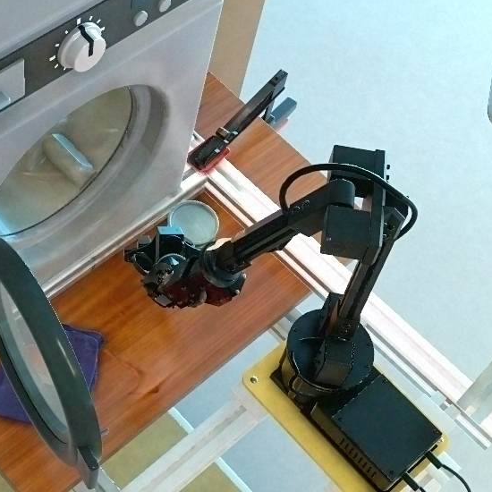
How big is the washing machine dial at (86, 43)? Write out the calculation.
Actual size ~ 4.9 cm
Edge pixels: (64, 67), (100, 30)
Size in the image = sqrt((100 - 64)**2 + (67 - 30)**2) = 52 px
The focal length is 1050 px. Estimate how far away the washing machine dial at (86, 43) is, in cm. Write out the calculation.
Depth = focal length * actual size / size in the image = 1050 * 4.9 / 52 = 98.9 cm
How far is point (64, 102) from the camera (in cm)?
101.7
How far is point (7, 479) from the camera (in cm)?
120.3
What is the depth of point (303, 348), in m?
1.173
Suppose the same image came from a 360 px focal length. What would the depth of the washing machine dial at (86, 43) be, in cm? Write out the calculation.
Depth = focal length * actual size / size in the image = 360 * 4.9 / 52 = 33.9 cm
